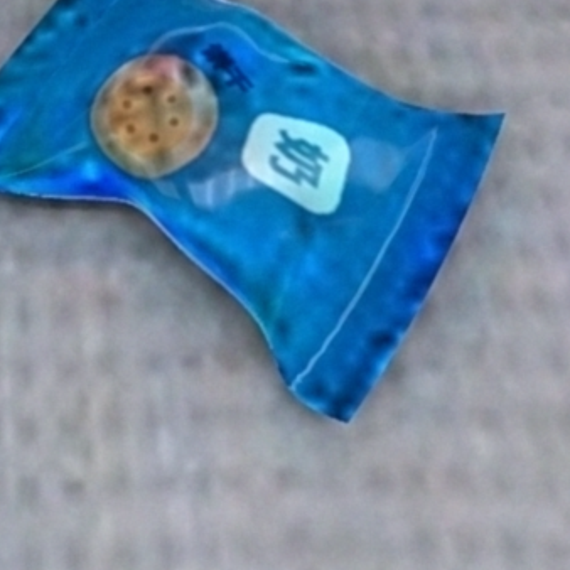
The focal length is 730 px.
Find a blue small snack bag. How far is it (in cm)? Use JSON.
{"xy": [265, 161], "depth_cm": 13.6}
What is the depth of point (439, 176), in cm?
14.7
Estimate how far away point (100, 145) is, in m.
0.140
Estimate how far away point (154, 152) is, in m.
0.137
